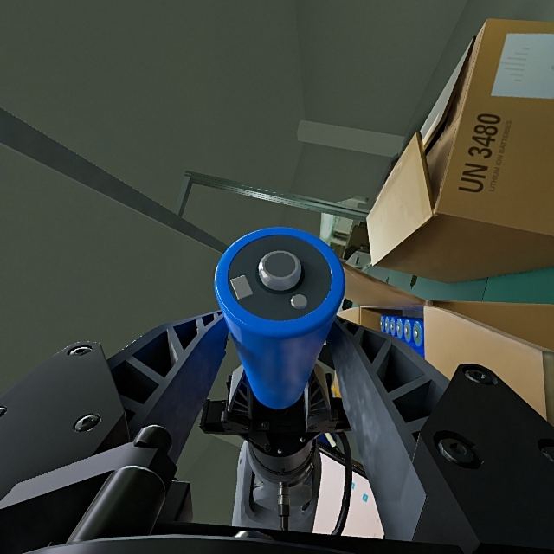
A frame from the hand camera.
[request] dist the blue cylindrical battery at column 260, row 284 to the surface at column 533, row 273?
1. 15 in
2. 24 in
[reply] 2.
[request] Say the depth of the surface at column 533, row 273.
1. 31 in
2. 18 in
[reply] 2.
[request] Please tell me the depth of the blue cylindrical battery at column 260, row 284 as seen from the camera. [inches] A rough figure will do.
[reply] 3 in
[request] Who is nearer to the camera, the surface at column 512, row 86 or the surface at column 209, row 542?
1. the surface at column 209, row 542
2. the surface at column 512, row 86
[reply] 1.
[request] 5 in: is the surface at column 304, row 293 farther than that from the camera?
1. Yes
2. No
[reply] 2.
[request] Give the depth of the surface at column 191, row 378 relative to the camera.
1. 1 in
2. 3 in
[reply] 2.
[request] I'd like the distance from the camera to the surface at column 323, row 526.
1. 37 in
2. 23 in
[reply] 2.
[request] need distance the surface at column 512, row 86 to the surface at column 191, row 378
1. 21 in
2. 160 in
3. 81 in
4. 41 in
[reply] 1.
